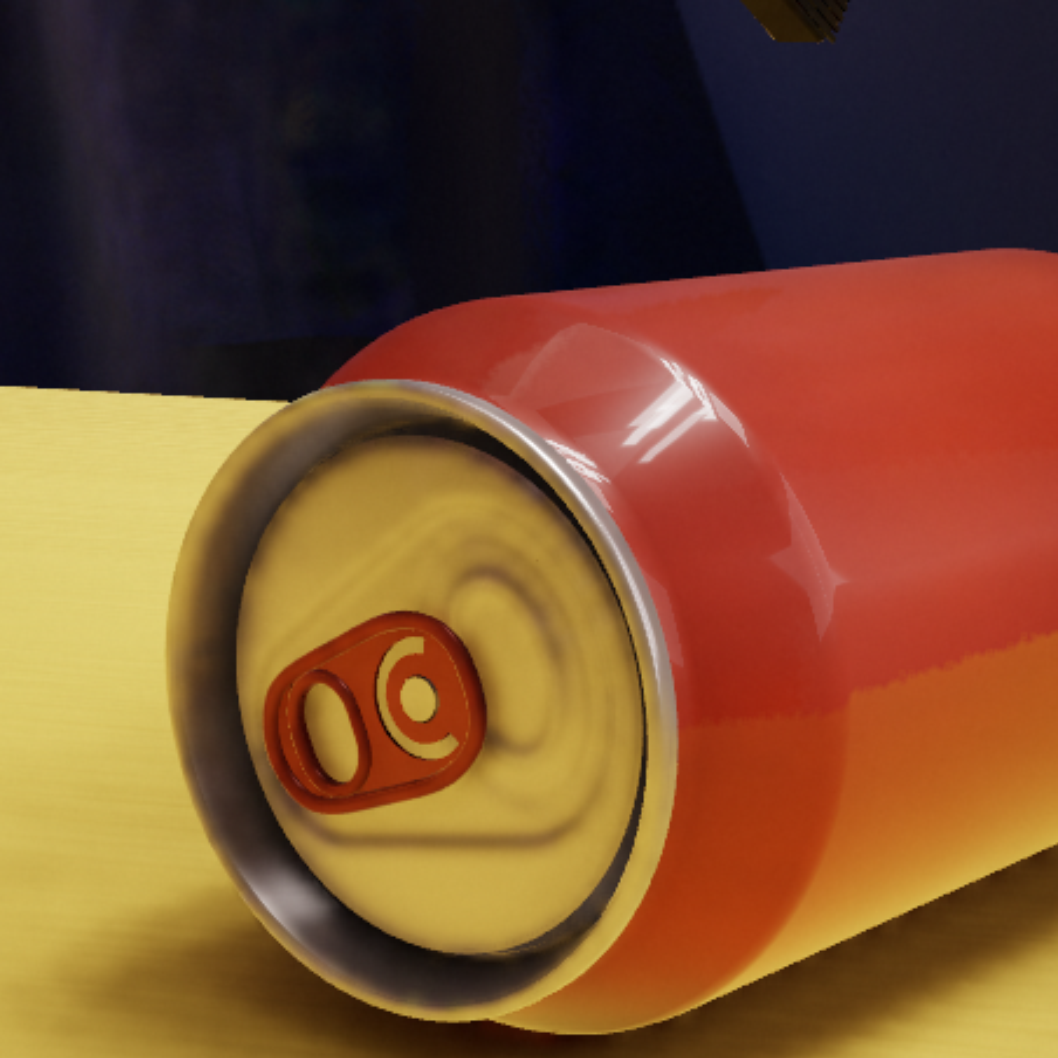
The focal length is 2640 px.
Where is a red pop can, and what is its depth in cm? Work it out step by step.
Position in the image: (572, 588)
Endpoints: (670, 281), (739, 987)
Apparent size = √((739 - 670)² + (987 - 281)²) = 709 px
Physical size ≈ 6.1 cm
Distance from the camera = focal length × physical size / apparent size = 2640 × 6.1 / 709 = 22.7 cm
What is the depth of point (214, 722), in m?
0.239
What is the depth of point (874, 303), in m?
0.246
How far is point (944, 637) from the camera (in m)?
0.222
